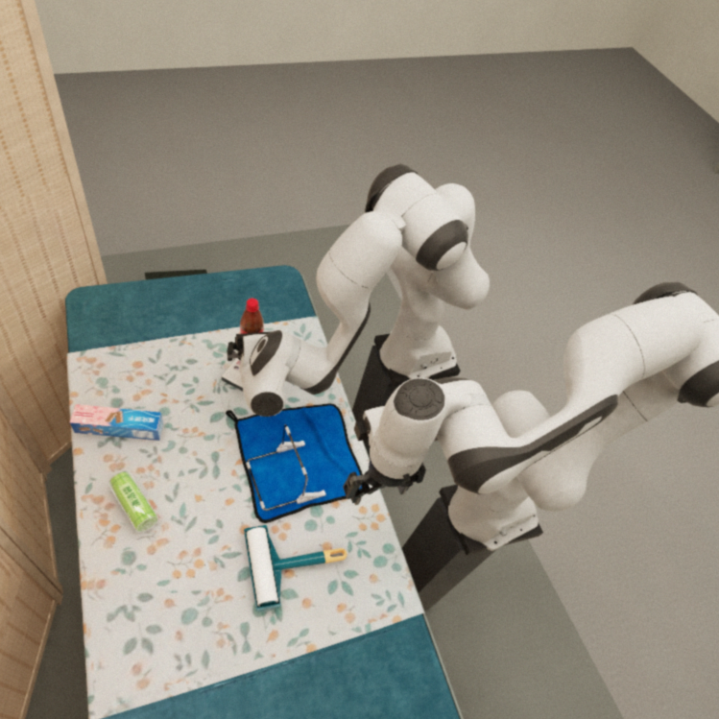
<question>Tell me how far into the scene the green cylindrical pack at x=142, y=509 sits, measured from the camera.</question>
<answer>approx. 1.22 m</answer>
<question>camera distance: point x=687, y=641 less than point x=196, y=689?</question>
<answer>no</answer>
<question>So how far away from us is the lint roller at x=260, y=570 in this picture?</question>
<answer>approx. 1.19 m</answer>
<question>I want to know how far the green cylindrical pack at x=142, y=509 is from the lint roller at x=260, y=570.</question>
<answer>approx. 0.30 m</answer>
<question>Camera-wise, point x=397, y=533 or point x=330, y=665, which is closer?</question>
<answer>point x=330, y=665</answer>
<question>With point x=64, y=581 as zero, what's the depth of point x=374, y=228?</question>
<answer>approx. -0.76 m</answer>
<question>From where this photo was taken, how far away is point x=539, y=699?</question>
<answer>approx. 1.85 m</answer>
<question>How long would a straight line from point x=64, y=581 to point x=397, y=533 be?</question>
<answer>approx. 1.18 m</answer>
